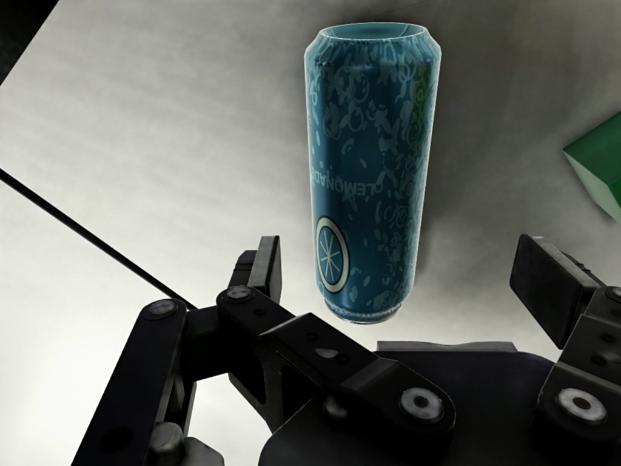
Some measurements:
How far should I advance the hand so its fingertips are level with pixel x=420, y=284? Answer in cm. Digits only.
13.1

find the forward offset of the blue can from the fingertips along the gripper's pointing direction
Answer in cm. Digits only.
4.4

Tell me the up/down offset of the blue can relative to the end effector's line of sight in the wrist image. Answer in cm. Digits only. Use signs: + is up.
+3.1

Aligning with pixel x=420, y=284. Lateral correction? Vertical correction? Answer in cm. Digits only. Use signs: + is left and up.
-5.0, -9.7

